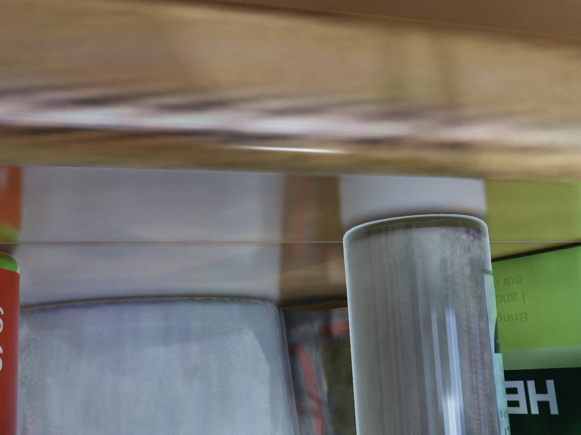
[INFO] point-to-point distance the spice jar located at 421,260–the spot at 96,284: 166 millimeters
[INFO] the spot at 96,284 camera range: 311 millimeters
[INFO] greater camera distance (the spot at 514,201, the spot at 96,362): the spot at 96,362
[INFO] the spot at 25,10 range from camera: 136 millimeters
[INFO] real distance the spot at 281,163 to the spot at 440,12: 79 millimeters
